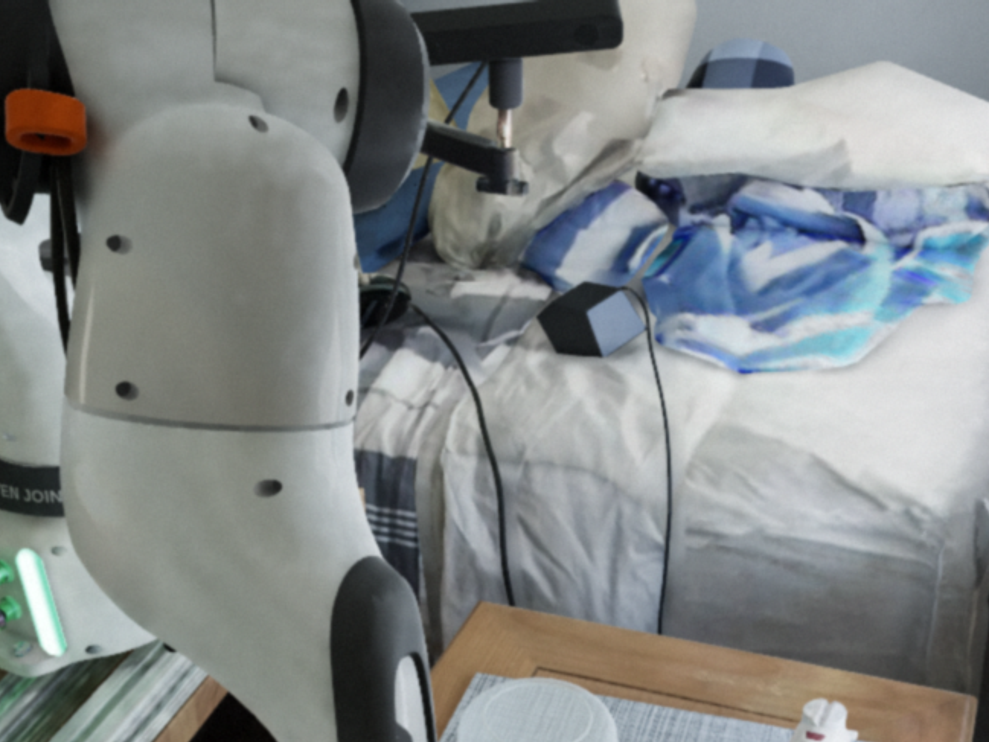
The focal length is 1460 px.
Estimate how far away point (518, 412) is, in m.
1.574
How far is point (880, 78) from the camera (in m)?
1.790
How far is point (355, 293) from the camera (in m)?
0.543
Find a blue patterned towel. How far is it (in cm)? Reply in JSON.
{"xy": [788, 326], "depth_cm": 171.9}
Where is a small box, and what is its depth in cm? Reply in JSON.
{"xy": [572, 322], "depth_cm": 167.2}
